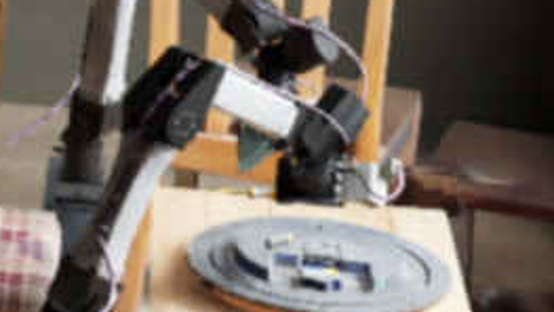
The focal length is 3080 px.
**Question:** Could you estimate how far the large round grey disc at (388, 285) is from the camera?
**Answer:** around 14.7 ft

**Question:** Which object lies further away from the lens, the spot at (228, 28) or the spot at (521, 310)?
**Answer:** the spot at (521, 310)

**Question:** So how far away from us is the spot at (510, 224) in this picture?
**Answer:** around 20.3 ft

